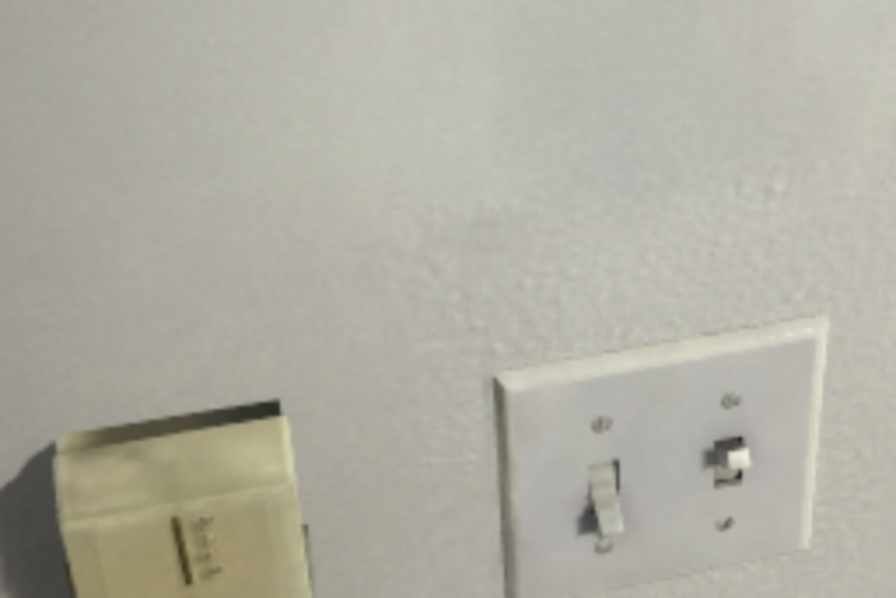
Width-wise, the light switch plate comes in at 5 in.
